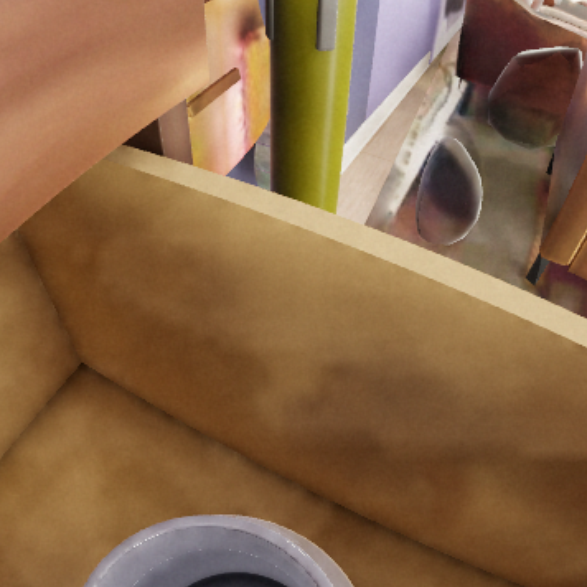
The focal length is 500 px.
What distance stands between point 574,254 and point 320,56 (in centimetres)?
122.6

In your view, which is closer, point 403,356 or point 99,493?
point 403,356

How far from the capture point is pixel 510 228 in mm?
1611

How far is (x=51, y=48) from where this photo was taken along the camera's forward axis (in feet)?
0.282

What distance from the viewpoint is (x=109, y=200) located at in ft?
0.571

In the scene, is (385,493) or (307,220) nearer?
(307,220)

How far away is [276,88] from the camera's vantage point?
363 mm

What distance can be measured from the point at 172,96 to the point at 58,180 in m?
0.043

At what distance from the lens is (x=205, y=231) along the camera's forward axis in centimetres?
16.0

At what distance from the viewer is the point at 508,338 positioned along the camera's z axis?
0.127m

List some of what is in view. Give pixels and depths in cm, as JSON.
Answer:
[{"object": "green pole", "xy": [299, 147], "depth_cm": 39.0}]

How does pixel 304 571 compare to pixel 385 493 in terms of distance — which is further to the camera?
pixel 385 493

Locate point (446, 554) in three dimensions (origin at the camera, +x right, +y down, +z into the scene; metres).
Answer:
(0.090, 0.149, 0.254)

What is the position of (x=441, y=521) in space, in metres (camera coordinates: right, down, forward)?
(0.075, 0.113, 0.226)

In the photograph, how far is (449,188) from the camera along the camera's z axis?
4.510ft

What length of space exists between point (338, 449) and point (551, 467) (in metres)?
0.099

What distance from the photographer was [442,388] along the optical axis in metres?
0.155

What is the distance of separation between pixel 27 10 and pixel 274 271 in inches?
4.09
